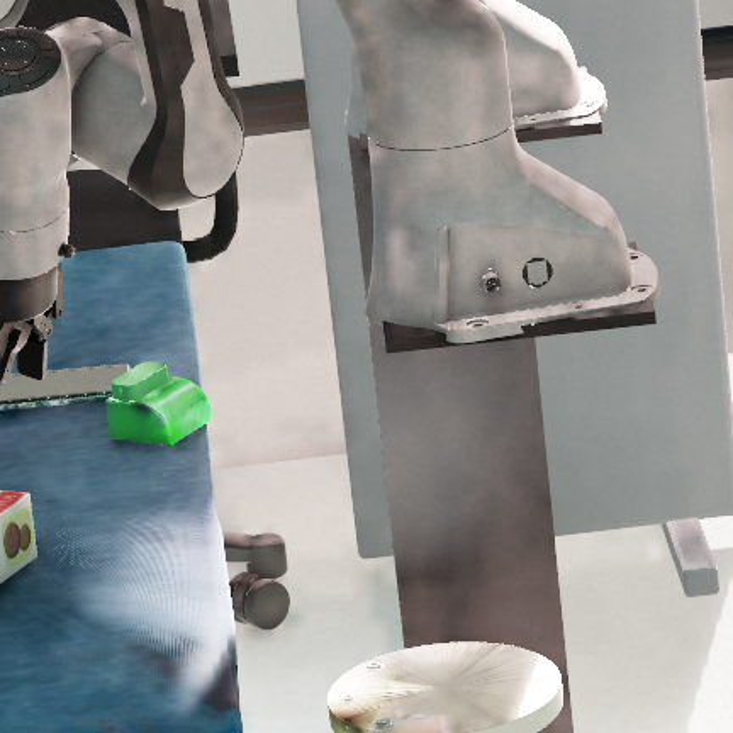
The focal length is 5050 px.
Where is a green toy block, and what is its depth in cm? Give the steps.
Location: (148, 391)
Endpoints: (108, 397), (210, 409)
Apparent size = √((210 − 108)² + (409 − 397)²) = 103 px
Actual size ≈ 8.8 cm
Distance = focal length × actual size / apparent size = 5050 × 8.8 / 103 = 431.5 cm
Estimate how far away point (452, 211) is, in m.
3.77
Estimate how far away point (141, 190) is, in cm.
371.6
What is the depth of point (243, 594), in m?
5.80
